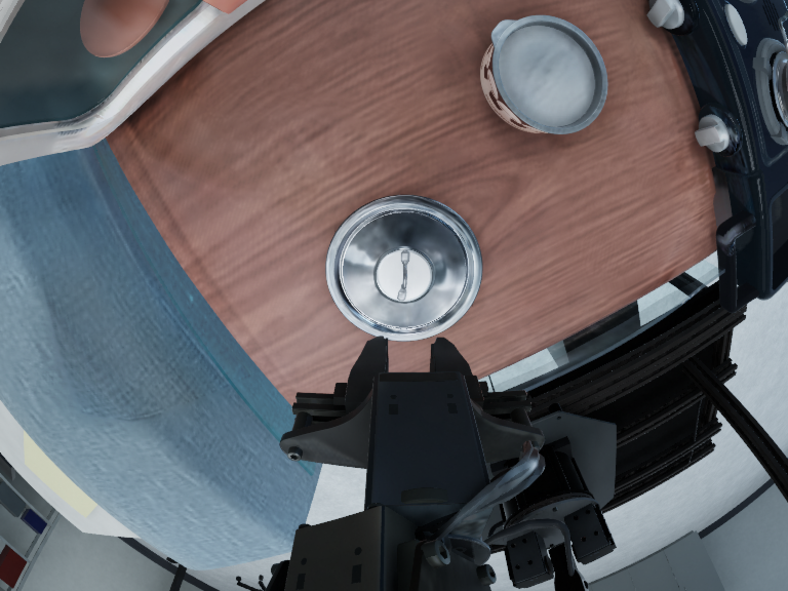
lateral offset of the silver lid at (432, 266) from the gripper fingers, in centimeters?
1.6 cm to the right.
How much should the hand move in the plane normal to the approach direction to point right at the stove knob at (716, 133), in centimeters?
21.0 cm to the right and 14.0 cm up.
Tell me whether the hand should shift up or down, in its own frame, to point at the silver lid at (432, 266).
Up.
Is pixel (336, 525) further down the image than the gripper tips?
Yes.
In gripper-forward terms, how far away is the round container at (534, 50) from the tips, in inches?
1.4 in.
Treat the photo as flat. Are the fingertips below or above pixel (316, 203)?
Below.
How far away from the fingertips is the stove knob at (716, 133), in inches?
10.0 in.
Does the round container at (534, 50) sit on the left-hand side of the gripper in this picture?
No.
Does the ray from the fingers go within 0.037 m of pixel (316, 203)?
No.
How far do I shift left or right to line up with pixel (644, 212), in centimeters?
17.2 cm to the right.
